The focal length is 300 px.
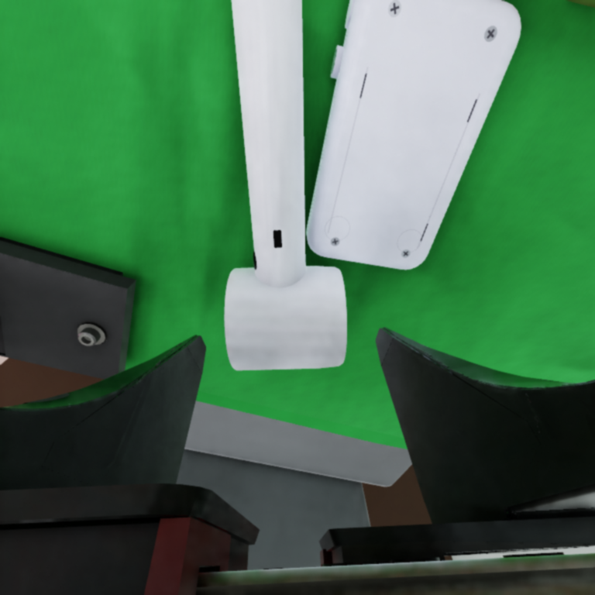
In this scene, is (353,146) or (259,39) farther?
(353,146)

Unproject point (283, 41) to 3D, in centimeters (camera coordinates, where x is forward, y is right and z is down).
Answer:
(10.1, -0.5, -8.6)

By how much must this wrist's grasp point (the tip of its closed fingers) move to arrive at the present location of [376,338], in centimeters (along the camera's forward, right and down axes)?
(0.8, 4.4, 0.6)

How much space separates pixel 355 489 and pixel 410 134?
81.1cm

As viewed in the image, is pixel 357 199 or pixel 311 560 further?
pixel 311 560

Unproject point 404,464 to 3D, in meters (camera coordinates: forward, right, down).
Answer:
(0.700, 0.248, 0.388)

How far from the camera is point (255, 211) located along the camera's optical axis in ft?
0.422

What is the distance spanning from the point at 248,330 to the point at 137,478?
6.5 cm

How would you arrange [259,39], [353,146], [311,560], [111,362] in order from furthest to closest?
[311,560] > [111,362] > [353,146] > [259,39]

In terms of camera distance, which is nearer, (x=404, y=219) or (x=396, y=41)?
(x=396, y=41)

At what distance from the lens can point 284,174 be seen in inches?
4.68

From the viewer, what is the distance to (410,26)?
0.109 metres

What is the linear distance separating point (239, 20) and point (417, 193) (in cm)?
9.5

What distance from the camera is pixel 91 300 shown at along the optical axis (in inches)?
6.47

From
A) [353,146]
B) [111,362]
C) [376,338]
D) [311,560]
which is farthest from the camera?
[311,560]

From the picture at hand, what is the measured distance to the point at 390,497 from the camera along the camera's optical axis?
1034mm

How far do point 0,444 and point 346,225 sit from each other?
0.134 meters

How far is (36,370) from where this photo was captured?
3.150 ft

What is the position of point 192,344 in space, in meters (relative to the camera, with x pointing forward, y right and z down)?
(0.133, -0.046, 0.021)

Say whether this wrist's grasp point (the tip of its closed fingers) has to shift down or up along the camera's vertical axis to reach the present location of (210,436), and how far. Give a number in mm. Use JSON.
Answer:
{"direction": "down", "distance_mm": 277}

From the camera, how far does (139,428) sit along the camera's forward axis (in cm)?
9.0

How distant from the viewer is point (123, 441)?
8.2 centimetres

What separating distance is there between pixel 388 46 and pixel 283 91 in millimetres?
43

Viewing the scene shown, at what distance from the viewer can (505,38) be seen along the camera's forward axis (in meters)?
0.111

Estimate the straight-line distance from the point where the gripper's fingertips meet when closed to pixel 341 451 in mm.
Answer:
625

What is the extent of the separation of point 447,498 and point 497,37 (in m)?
0.161

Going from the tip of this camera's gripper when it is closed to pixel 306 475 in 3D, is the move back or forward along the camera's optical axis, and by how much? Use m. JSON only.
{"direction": "forward", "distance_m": 0.570}
